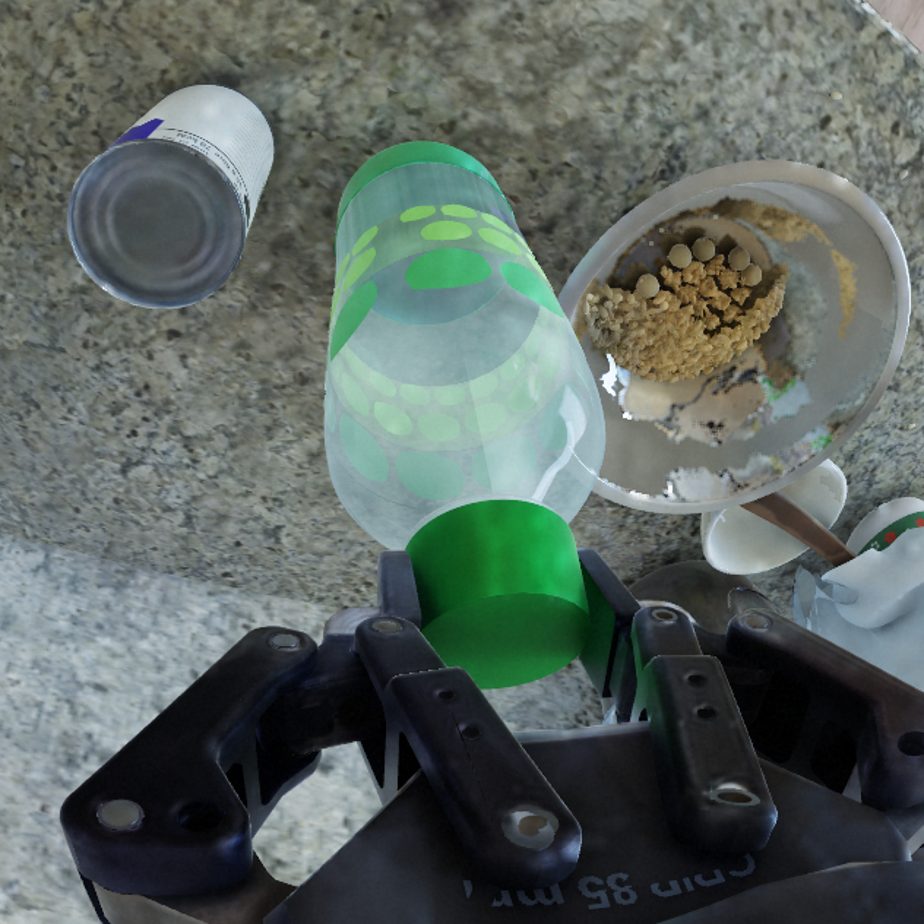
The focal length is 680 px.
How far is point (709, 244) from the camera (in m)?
0.36
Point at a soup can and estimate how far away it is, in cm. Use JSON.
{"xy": [170, 174], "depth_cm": 24.1}
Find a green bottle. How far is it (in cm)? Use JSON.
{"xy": [417, 427], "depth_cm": 16.3}
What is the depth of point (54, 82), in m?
0.30
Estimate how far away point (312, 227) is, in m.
0.37
